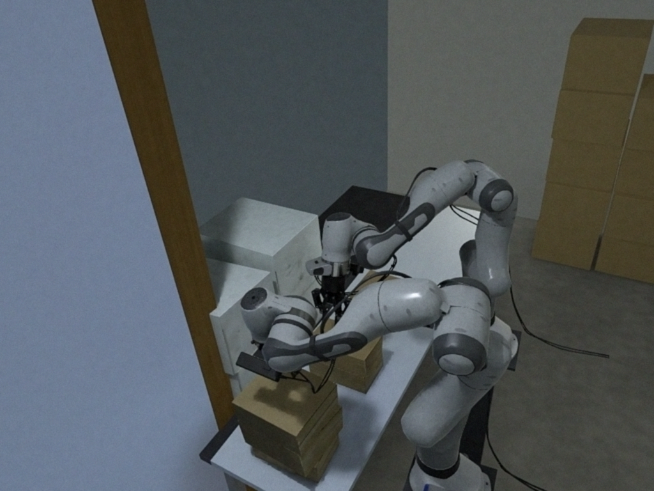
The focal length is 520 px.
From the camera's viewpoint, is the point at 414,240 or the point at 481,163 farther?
the point at 414,240

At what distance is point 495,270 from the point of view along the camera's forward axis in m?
1.64

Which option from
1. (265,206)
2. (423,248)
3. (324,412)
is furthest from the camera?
(423,248)

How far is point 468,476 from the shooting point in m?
1.39

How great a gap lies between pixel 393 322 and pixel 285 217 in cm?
93.0

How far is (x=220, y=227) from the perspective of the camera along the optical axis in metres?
1.87

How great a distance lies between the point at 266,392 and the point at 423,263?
1166 millimetres

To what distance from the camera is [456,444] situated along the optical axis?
1322 millimetres

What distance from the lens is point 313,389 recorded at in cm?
135.9

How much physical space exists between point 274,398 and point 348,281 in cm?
94.1

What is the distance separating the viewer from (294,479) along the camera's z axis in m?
1.53

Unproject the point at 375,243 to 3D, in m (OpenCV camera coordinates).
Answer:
(0.134, -0.006, 1.415)

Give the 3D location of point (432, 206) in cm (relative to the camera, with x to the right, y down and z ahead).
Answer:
(29.6, -10.8, 144.7)

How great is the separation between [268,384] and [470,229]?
1.52 m

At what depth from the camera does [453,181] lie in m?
1.46

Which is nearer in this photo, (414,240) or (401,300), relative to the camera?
(401,300)

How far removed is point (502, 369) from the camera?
1071mm
